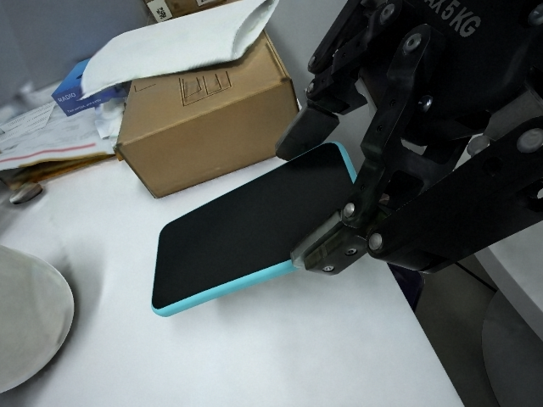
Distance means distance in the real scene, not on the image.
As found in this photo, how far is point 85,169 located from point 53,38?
34.9cm

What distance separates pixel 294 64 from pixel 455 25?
0.76 m

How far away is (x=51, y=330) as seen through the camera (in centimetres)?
25.4

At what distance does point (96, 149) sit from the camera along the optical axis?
45.2cm

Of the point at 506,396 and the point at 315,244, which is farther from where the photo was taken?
the point at 506,396

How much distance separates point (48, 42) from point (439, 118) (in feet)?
2.53

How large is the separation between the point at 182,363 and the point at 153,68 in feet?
1.11

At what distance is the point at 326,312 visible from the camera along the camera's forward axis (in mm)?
239

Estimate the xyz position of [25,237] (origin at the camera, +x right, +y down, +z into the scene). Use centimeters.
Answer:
(-30.7, 4.3, 40.1)

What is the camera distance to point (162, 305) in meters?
0.20

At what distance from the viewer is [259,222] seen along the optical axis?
190mm

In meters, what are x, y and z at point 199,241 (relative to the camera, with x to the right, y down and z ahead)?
(-0.045, 0.024, 0.209)

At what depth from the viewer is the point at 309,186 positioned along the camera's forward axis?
0.18 meters

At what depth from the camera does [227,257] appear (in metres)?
0.19

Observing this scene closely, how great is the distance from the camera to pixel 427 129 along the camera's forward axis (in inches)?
4.57

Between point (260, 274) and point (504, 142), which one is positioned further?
point (260, 274)

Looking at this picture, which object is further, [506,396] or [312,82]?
[506,396]

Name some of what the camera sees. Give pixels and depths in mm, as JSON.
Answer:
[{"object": "smartphone", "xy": [215, 259], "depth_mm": 192}, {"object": "white envelope", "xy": [140, 52], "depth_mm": 437}]
